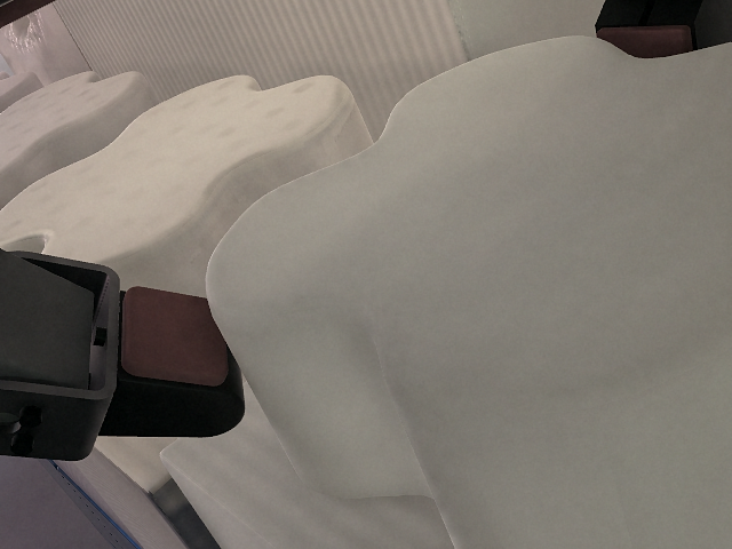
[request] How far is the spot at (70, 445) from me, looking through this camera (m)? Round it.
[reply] 0.15 m
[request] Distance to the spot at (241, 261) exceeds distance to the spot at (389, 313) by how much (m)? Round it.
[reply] 0.03 m
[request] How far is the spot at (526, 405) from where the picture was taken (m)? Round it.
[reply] 0.11 m
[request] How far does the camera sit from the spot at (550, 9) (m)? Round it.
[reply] 0.27 m
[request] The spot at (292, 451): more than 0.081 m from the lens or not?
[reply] Yes
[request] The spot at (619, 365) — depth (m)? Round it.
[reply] 0.10 m
